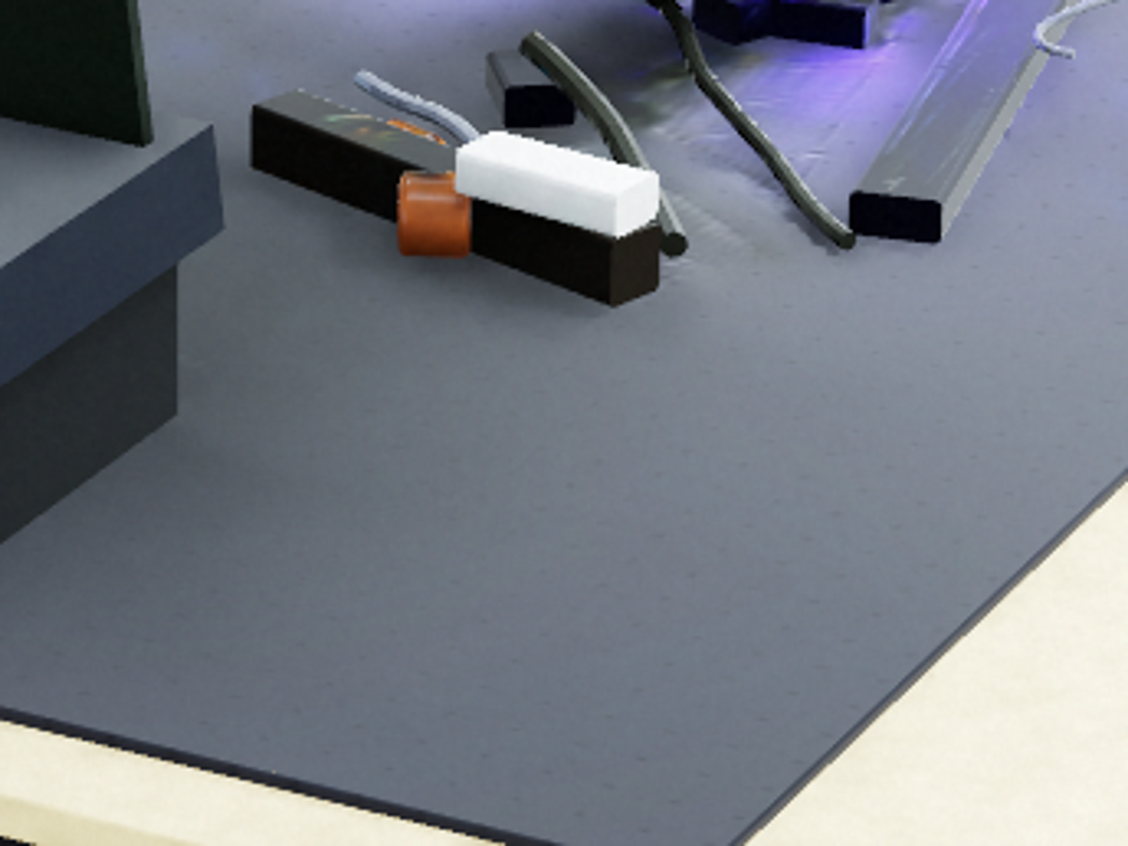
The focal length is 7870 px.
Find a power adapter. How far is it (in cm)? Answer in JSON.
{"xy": [493, 165], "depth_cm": 325.3}
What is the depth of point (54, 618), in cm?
296.1
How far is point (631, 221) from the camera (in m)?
3.233
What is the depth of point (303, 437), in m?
3.116
